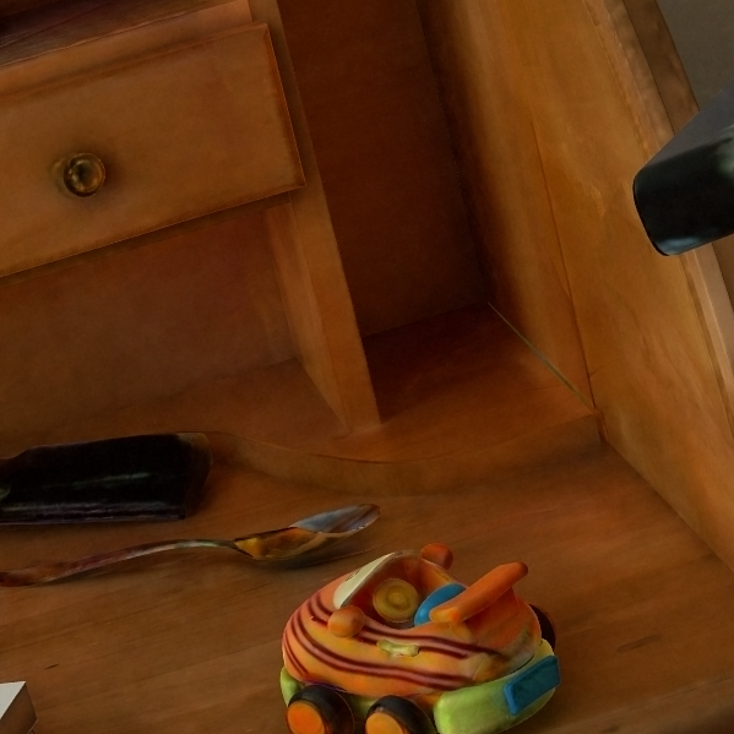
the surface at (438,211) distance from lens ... 1.8 metres
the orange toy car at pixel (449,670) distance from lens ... 1.3 metres
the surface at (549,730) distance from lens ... 1.3 metres
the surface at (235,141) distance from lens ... 1.6 metres
